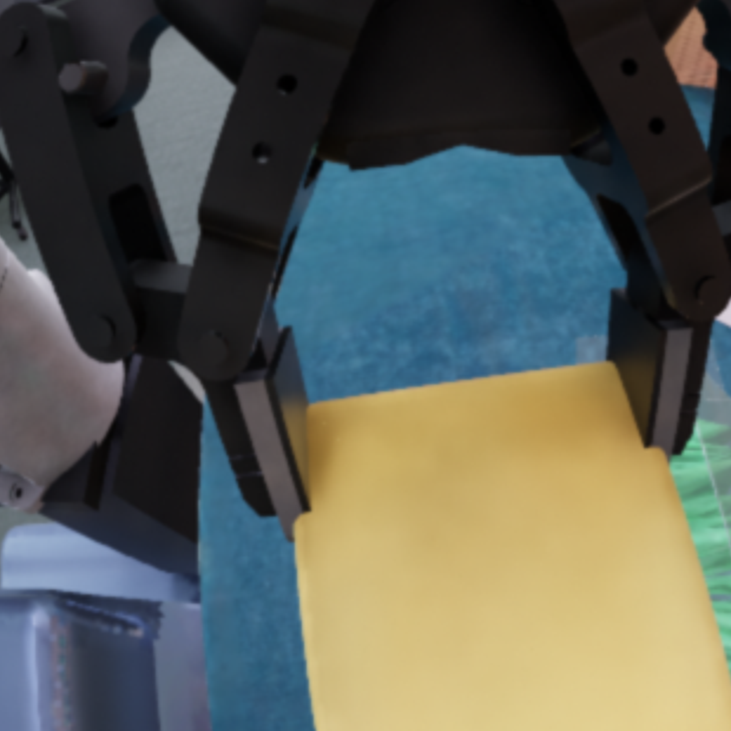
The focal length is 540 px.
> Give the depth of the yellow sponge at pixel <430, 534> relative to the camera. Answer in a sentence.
The depth is 3.6 in.
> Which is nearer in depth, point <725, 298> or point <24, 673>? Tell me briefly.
Point <725, 298>, it seems.
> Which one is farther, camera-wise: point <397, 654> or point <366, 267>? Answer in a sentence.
The farther one is point <366, 267>.
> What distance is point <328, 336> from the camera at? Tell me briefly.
About 16.4 in.
